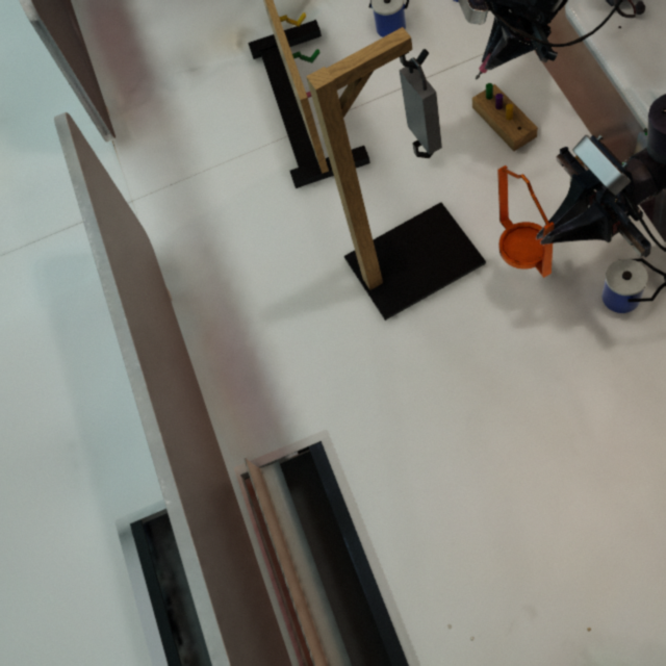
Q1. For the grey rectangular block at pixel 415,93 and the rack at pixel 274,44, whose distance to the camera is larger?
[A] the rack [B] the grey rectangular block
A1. A

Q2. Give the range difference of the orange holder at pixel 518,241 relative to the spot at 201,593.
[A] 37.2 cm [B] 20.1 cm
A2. A

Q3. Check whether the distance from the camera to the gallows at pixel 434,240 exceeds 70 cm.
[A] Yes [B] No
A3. A

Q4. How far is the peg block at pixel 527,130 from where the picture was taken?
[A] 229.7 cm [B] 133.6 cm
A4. B

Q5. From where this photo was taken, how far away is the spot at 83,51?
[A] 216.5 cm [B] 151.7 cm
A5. B

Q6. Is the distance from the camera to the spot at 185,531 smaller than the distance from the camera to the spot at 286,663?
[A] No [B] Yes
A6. B

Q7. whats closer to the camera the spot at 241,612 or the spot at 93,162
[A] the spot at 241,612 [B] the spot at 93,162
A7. A

